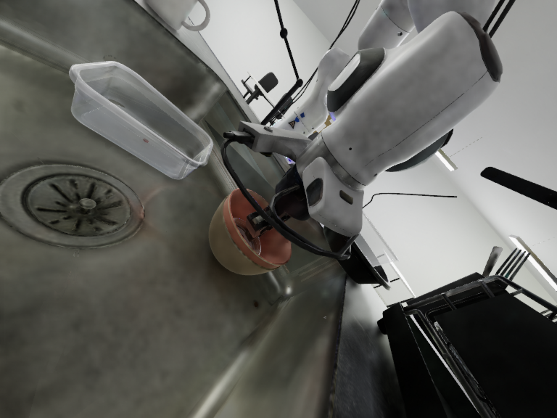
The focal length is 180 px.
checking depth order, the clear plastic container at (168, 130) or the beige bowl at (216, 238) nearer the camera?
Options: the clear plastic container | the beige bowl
the beige bowl
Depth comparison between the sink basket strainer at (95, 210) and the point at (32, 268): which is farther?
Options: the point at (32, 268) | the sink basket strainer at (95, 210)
the sink basket strainer at (95, 210)
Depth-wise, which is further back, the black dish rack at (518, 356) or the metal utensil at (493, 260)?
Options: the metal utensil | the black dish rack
the metal utensil
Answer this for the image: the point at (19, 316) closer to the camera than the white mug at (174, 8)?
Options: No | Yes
Yes
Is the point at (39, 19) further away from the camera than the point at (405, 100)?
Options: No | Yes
Yes
